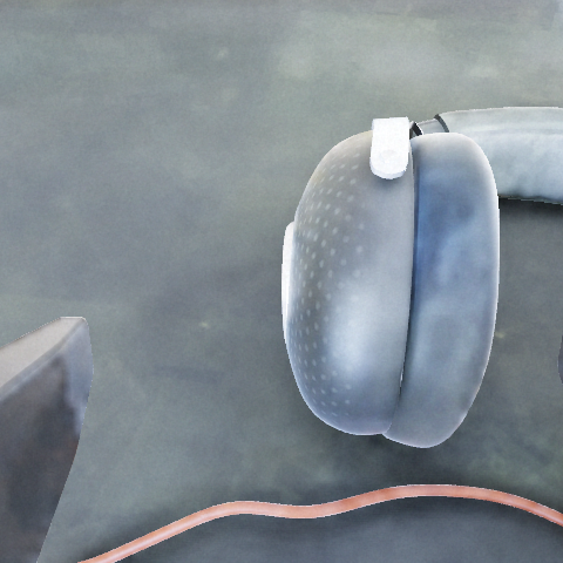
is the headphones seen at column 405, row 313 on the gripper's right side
Yes.
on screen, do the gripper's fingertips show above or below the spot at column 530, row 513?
Above.
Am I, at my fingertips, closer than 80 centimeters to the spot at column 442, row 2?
Yes.
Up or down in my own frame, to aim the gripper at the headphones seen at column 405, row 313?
Down.
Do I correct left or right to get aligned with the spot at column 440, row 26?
Right.
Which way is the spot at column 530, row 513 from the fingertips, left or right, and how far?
Right 8.1 centimeters.
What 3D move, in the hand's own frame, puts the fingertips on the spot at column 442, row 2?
Right 9.7 centimeters, up 3.4 centimeters, forward 36.1 centimeters.
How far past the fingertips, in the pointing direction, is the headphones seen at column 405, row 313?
Approximately 7.2 centimeters.
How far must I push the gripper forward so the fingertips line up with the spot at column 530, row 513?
Approximately 8.9 centimeters.
